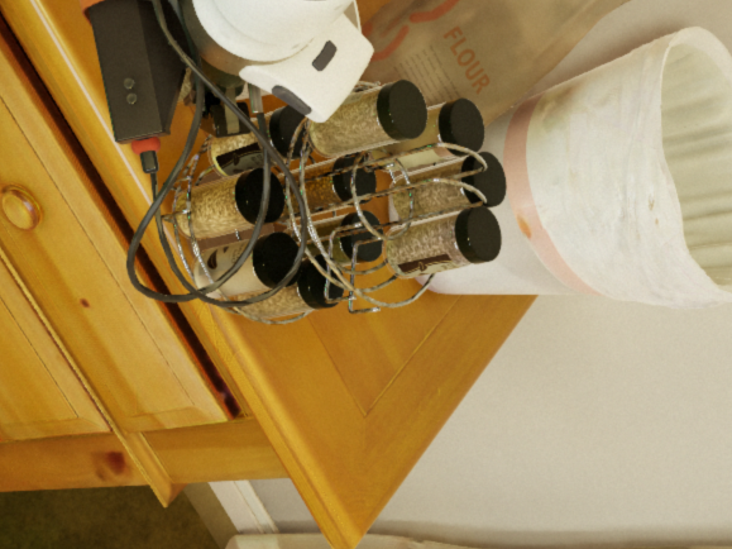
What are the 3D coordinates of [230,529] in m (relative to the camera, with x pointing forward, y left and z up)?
(2.240, 0.234, -0.440)

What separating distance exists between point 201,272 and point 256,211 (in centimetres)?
8.1

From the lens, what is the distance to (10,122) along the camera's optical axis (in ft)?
3.750

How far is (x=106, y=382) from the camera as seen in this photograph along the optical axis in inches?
50.80

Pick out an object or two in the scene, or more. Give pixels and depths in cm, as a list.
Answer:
- wire spice rack [330,259]: 95.3 cm
- white waste container [664,265]: 109.0 cm
- spice jar [211,222]: 102.7 cm

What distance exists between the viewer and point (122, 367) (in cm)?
126.4

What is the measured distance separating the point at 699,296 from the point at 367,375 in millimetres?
318

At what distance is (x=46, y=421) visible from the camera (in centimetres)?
141.3

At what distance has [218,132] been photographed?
3.095ft

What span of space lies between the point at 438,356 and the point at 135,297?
12.56 inches

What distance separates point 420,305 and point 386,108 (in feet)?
1.337

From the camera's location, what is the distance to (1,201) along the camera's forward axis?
3.981ft

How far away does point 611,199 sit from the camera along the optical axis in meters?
1.088

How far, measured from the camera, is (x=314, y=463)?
1.169m

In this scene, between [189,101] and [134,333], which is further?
[134,333]

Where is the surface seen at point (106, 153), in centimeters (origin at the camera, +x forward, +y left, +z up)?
(106.3, 21.3, 9.9)
